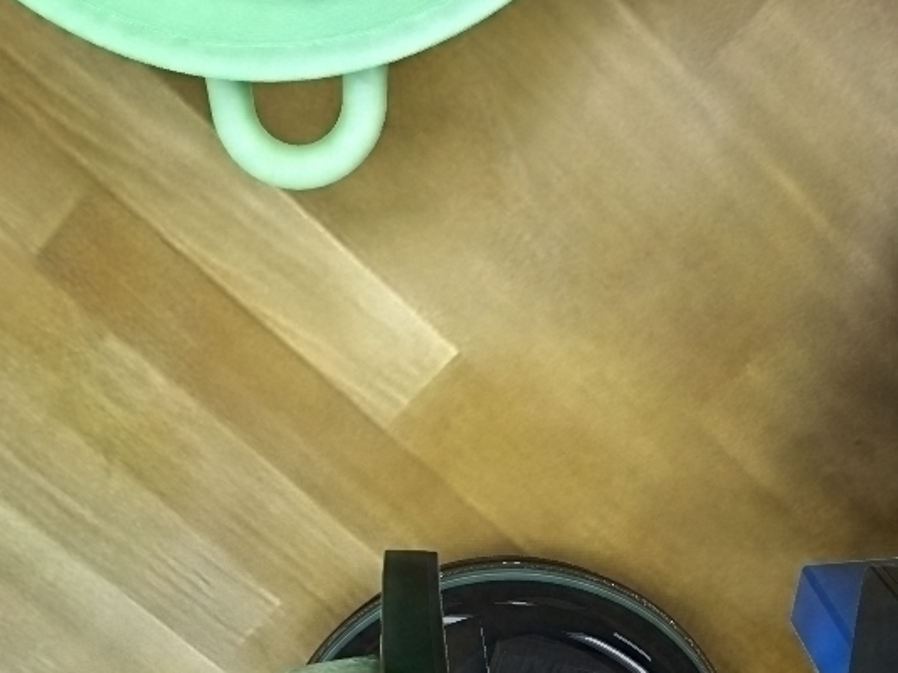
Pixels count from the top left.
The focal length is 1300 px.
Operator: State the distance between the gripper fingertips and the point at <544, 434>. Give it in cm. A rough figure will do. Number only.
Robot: 15
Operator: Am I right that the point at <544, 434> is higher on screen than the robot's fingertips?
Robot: yes
